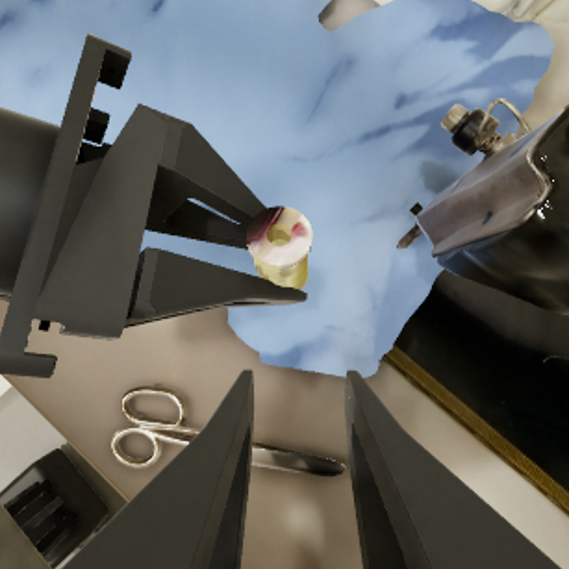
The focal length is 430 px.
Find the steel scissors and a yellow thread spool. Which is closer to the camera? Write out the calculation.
Steel scissors: pixel (169, 430), depth ~ 33.1 cm
Yellow thread spool: pixel (282, 265), depth ~ 14.0 cm
Comparison: 14.0 < 33.1
Answer: yellow thread spool
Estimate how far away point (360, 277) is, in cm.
34.1
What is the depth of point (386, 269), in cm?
34.6
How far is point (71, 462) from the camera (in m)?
0.82
